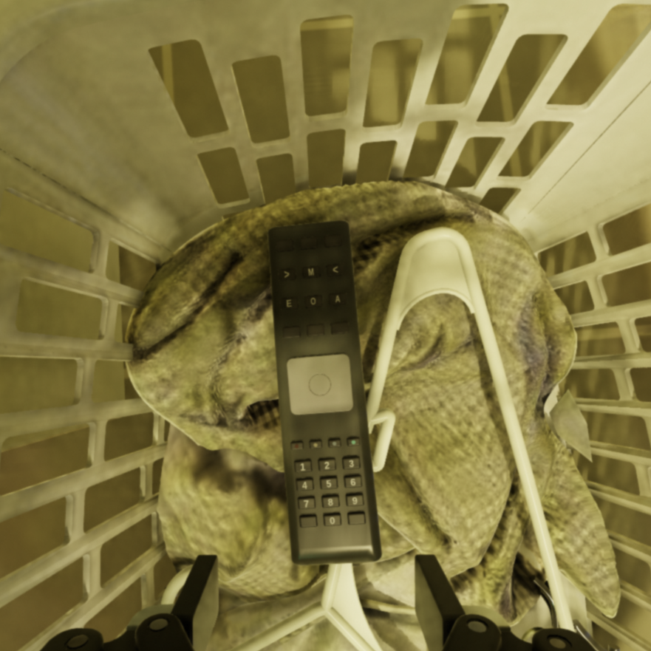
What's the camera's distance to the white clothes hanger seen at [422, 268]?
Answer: 275 mm.
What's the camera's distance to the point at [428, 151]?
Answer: 423 mm.
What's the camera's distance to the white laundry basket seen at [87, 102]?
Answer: 203 mm.
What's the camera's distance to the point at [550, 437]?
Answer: 352 mm.
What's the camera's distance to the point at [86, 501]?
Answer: 389 mm.
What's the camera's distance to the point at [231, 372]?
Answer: 288 mm.
